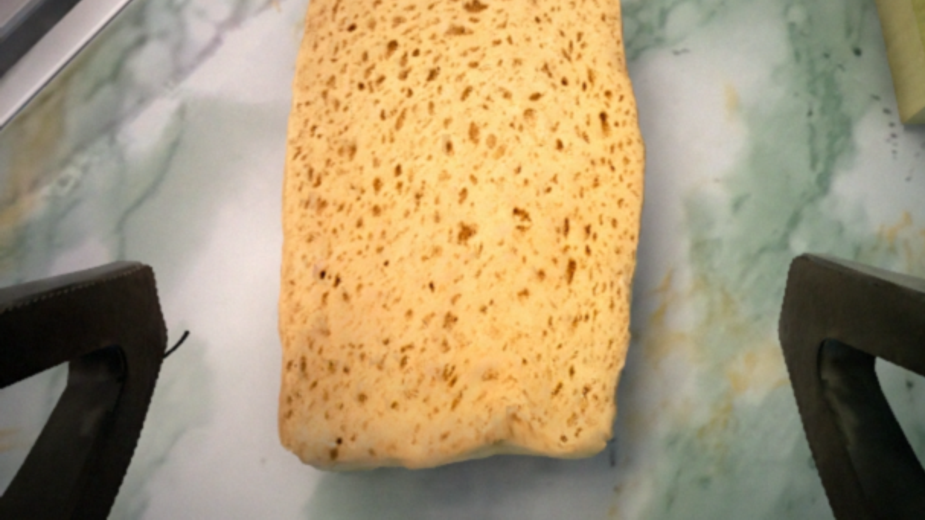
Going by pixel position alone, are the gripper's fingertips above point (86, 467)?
yes
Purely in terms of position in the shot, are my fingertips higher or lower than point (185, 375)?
higher
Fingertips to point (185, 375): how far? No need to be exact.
4 in
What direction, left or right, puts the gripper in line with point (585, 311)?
right
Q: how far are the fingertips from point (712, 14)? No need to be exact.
5 in
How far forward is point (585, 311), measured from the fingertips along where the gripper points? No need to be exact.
1 in
